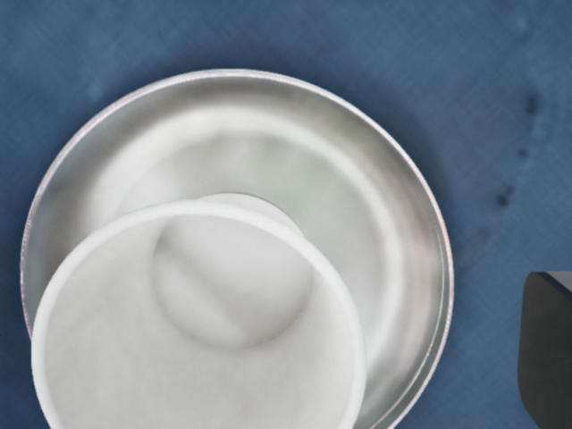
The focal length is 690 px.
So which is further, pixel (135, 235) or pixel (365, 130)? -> Pixel (365, 130)
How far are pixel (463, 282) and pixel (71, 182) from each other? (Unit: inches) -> 5.4 inches
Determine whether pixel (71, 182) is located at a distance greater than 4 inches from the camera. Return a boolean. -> True
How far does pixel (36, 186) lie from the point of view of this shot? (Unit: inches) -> 9.1 inches
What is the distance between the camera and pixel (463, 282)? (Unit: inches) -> 9.4 inches
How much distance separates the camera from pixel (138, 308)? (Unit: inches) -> 8.3 inches
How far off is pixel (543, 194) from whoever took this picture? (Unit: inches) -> 9.2 inches
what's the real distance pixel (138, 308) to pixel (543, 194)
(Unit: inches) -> 5.5 inches
